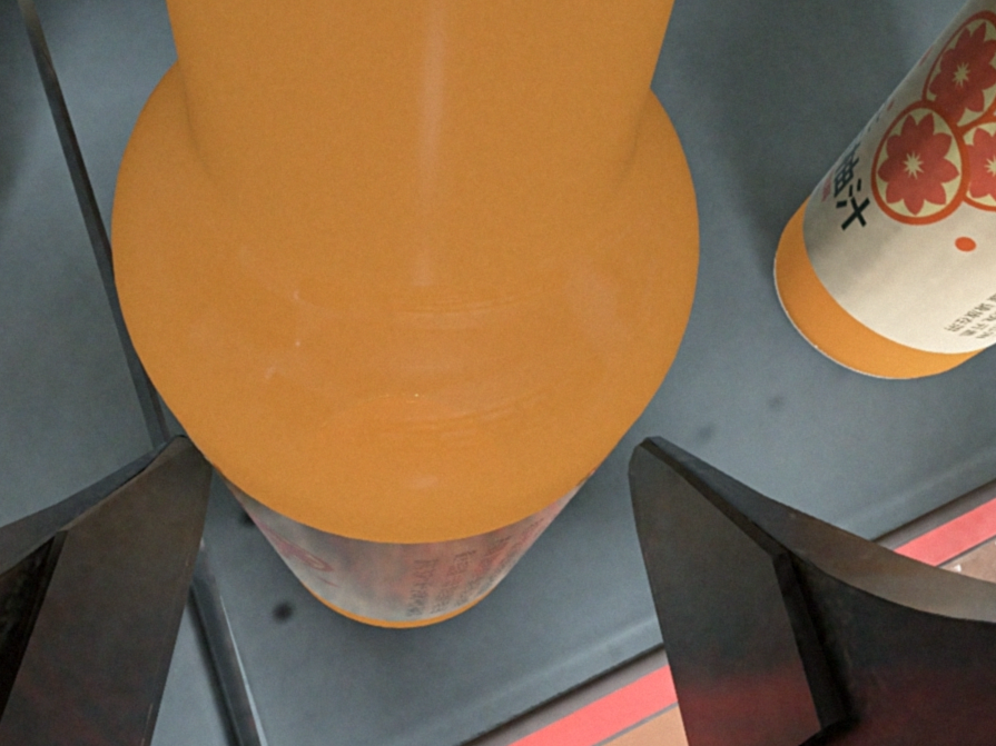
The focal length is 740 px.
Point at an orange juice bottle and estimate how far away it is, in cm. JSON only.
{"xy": [371, 291], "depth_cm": 5.7}
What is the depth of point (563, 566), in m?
0.191
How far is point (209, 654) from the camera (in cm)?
17.7
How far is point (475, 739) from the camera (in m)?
0.173
